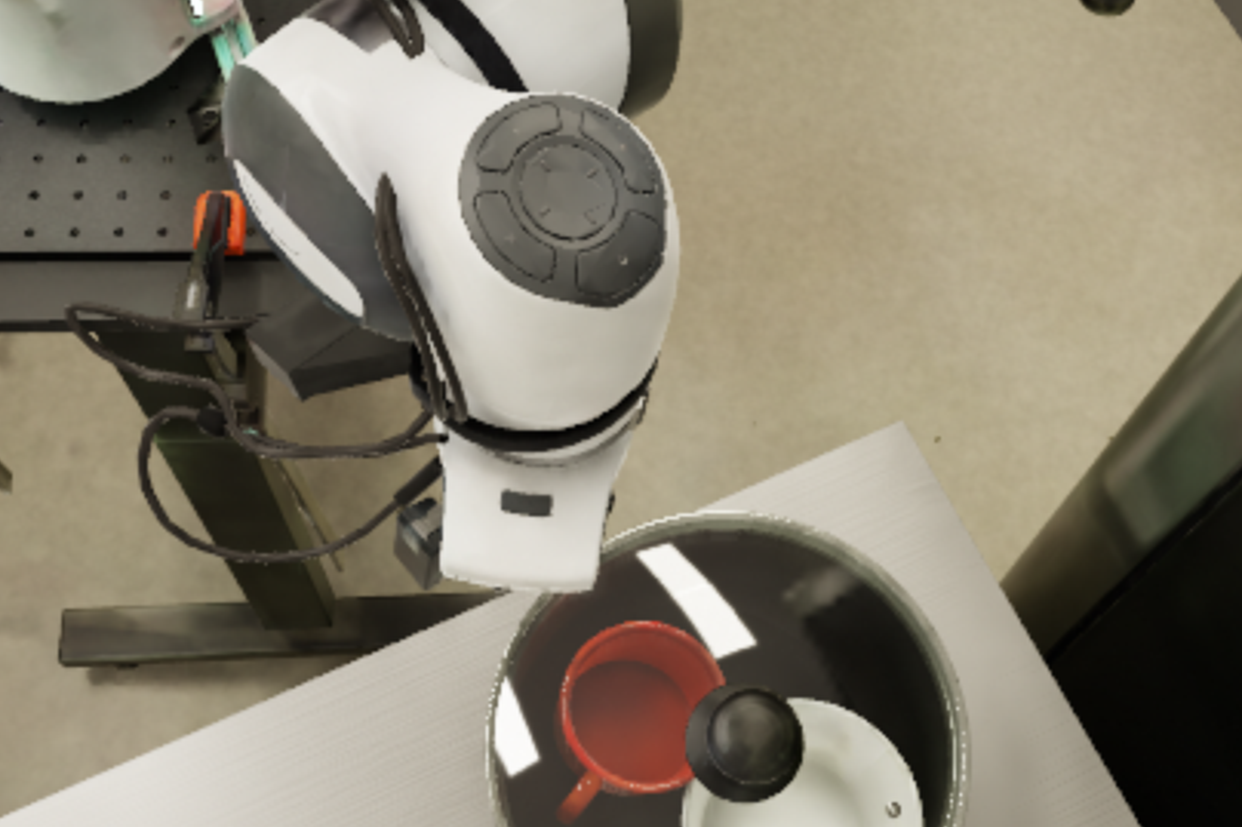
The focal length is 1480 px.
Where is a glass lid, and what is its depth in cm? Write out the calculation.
Position in the image: (644, 816)
Edges: (485, 757), (970, 757)
Size in the image = 970 − 485 = 485 px
True size ≈ 24.7 cm
Depth = focal length × true size ÷ size in the image = 1480 × 24.7 ÷ 485 = 75.4 cm
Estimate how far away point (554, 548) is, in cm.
59.5
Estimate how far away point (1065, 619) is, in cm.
107.4
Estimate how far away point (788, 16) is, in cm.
220.2
